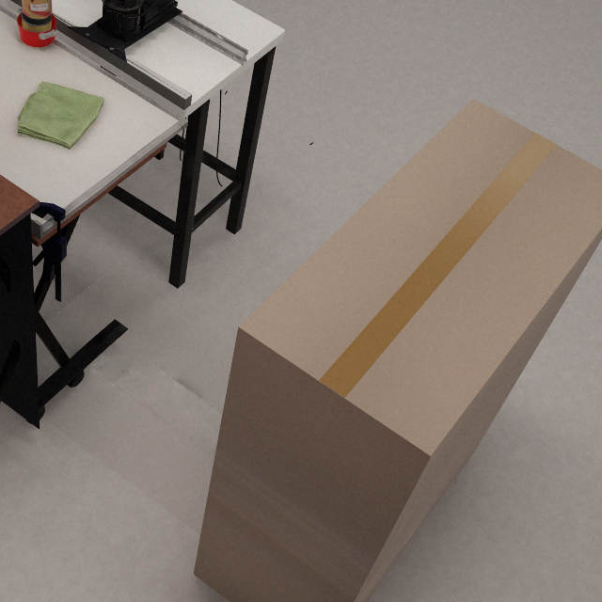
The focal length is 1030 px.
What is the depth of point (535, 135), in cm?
202.3
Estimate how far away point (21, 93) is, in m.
2.227
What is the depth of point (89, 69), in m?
2.312
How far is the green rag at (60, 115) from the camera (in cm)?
217.8
